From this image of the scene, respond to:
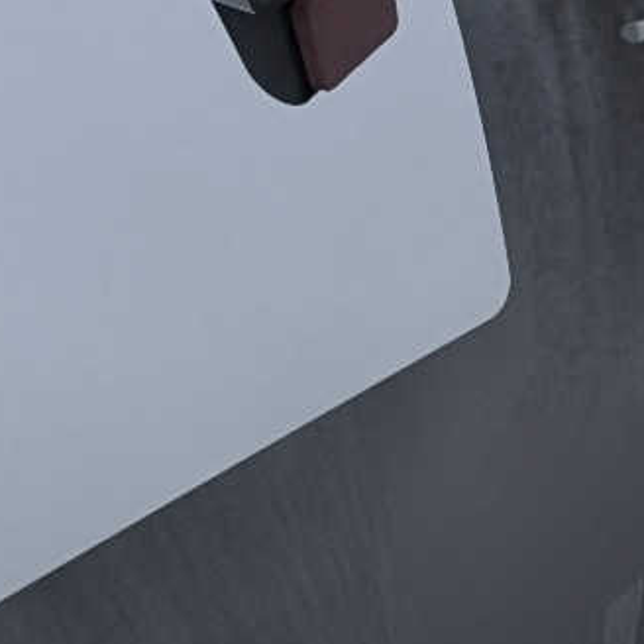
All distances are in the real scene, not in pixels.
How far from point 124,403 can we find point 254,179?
0.607 ft

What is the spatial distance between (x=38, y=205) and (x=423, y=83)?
0.31m

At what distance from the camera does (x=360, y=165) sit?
0.53 m

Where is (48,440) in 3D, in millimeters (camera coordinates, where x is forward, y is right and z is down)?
(458, -193, 79)

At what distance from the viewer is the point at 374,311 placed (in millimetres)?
573

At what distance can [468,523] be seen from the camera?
6.250ft

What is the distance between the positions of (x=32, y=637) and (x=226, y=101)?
1299mm

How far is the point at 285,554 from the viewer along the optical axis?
5.223 ft

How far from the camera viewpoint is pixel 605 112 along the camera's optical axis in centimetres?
175.0

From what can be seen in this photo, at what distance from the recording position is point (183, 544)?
1438mm

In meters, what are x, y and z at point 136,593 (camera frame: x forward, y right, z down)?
(1.407, -0.411, 0.593)

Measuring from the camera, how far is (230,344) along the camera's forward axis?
0.51 m

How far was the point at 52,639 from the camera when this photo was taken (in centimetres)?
132.2

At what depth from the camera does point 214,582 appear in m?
1.51

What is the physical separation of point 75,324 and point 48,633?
3.847ft

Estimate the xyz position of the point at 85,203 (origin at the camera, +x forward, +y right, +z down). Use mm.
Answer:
(433, -151, -82)

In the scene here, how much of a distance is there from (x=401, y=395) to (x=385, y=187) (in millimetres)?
1136

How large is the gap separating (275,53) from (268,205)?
0.39 metres
